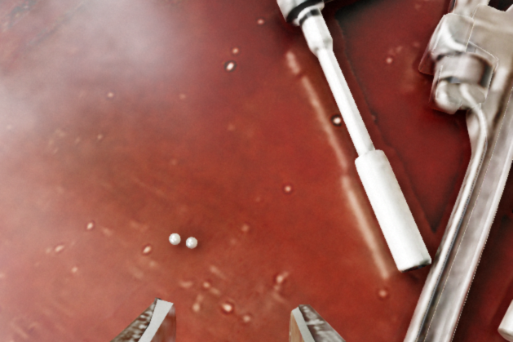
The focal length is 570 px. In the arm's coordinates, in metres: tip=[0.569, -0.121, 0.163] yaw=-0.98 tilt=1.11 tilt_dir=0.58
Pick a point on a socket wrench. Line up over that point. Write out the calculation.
Socket wrench: pixel (386, 193)
Spot straight below the gripper: (227, 330)
Gap right in the picture ~ 0.061 m
Gap up in the picture ~ 0.052 m
Picture right, in the arm's axes = (cos(yaw), sin(yaw)) = (cos(-0.98), sin(-0.98)) = (0.557, -0.830)
Picture up, in the arm's axes = (-sin(yaw), cos(yaw)) = (0.830, 0.557)
Move = gap right * picture right + gap up * picture up = 0.061 * (0.557, -0.830) + 0.052 * (0.830, 0.557) = (0.077, -0.022) m
New position = tip + move = (0.569, -0.121) + (0.077, -0.022) = (0.646, -0.143) m
Length of the move = sqrt(0.077**2 + (-0.022)**2) = 0.080 m
Lined up before moving (within 0.02 m)? 0.080 >= 0.02, so no
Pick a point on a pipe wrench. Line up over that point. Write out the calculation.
Pipe wrench: pixel (481, 46)
Spot straight below the gripper: (227, 330)
Gap right in the picture ~ 0.106 m
Gap up in the picture ~ 0.120 m
Picture right, in the arm's axes = (cos(yaw), sin(yaw)) = (cos(-0.98), sin(-0.98)) = (0.557, -0.830)
Picture up, in the arm's axes = (-sin(yaw), cos(yaw)) = (0.830, 0.557)
Move = gap right * picture right + gap up * picture up = 0.106 * (0.557, -0.830) + 0.120 * (0.830, 0.557) = (0.159, -0.021) m
New position = tip + move = (0.569, -0.121) + (0.159, -0.021) = (0.728, -0.142) m
Length of the move = sqrt(0.159**2 + (-0.021)**2) = 0.160 m
Lined up before moving (within 0.02 m)? 0.160 >= 0.02, so no
